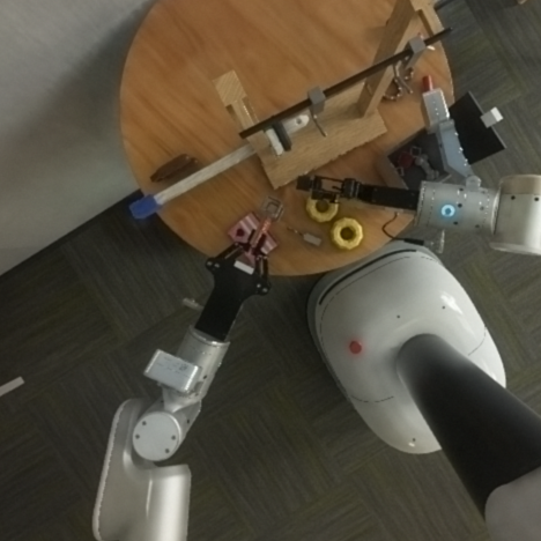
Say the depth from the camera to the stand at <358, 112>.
0.497 m

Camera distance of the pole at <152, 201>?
0.488 m

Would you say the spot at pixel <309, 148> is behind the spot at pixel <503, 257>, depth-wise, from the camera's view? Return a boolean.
false

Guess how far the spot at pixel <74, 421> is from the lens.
1.561 m

